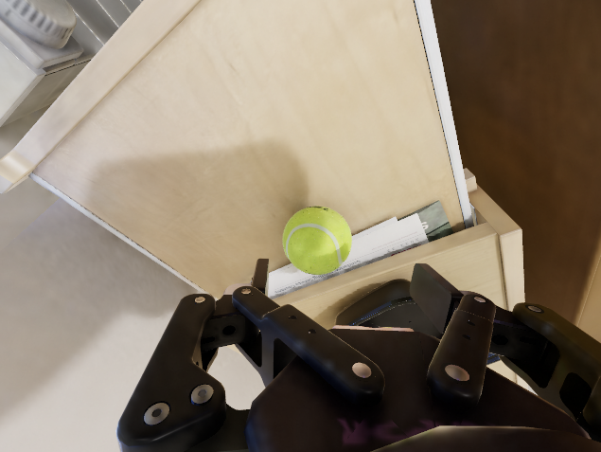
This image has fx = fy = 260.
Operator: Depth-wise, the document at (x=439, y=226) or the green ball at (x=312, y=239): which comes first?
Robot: Of the document at (x=439, y=226) and the green ball at (x=312, y=239), the camera is closer to the green ball.
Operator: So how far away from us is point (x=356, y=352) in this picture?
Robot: Point (x=356, y=352) lies at roughly 73 mm from the camera.
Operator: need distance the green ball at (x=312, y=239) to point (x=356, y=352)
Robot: Going straight from the green ball at (x=312, y=239) to point (x=356, y=352) covers 152 mm.
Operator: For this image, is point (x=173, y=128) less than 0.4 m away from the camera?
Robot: yes
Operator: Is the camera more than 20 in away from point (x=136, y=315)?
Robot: no
